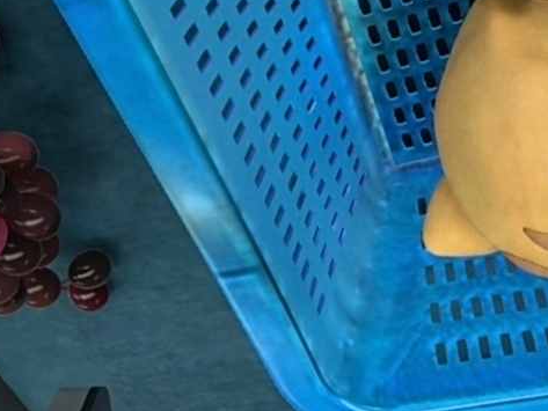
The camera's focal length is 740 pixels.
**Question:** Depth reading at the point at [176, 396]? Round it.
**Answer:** 42 cm

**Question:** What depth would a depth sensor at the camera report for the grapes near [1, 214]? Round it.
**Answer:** 28 cm

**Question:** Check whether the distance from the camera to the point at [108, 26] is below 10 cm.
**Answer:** No

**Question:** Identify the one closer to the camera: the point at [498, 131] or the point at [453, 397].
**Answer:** The point at [498, 131]

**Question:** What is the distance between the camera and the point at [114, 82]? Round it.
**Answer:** 18 cm

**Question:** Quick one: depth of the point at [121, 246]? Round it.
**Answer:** 36 cm

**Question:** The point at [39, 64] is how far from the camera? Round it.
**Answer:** 30 cm

